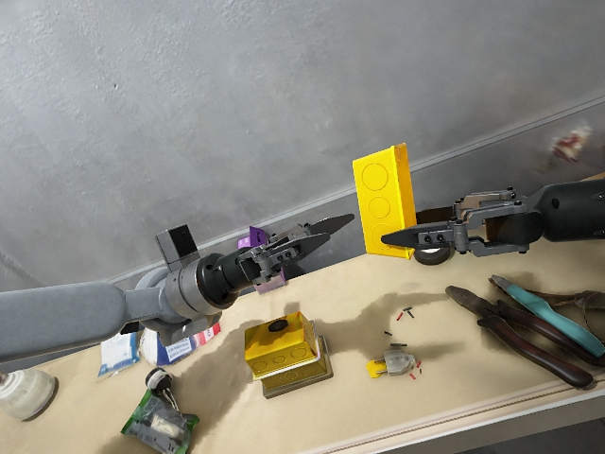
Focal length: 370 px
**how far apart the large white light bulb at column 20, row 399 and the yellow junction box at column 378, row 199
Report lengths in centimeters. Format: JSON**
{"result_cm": 78.6}

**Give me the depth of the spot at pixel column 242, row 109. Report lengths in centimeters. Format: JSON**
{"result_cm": 58.4}

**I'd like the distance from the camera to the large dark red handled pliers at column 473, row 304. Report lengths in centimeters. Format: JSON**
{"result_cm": 55.9}

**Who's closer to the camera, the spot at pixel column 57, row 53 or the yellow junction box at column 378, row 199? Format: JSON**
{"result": "yellow junction box at column 378, row 199"}

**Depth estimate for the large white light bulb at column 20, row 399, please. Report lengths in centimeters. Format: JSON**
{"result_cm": 69.5}

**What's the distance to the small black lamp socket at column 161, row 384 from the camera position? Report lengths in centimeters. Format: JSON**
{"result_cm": 63.5}

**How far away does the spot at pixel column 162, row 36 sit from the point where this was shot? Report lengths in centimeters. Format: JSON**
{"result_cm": 51.3}

